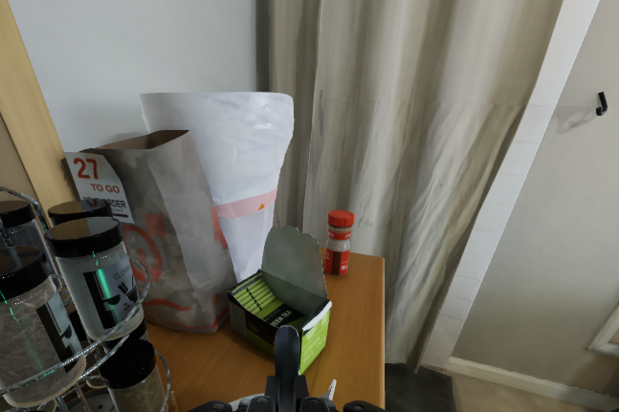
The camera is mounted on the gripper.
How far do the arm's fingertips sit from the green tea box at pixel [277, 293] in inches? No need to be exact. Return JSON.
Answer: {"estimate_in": 10}
